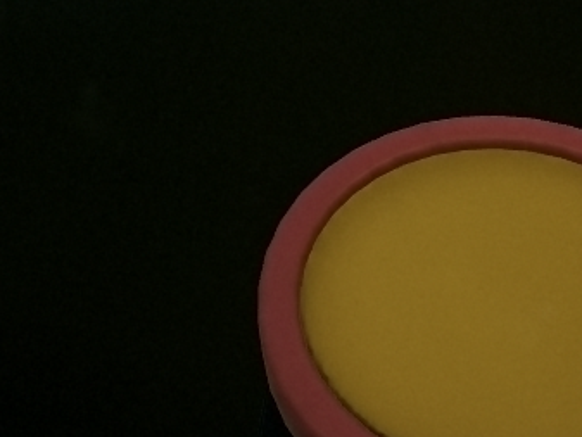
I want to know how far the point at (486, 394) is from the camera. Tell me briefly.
It's 4.1 inches away.

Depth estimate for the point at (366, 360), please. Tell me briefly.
The point at (366, 360) sits about 4.3 inches away.

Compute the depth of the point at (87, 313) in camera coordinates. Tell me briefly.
Looks like 8.4 inches.

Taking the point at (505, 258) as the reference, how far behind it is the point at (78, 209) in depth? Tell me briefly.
4.6 inches more distance.

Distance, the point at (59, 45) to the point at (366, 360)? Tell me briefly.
Close to 7.1 inches.

